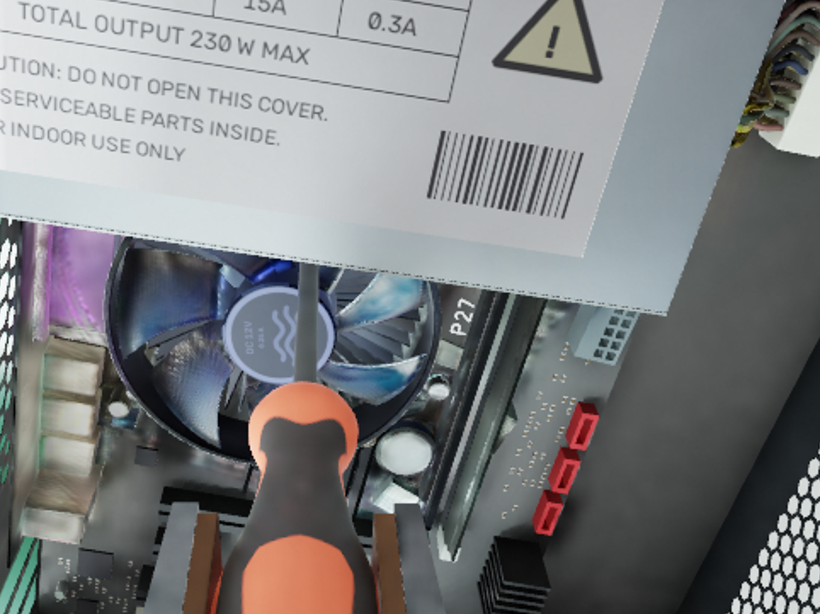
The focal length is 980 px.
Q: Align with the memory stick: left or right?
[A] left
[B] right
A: B
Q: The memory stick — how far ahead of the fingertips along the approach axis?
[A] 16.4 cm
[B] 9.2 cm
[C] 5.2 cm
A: A
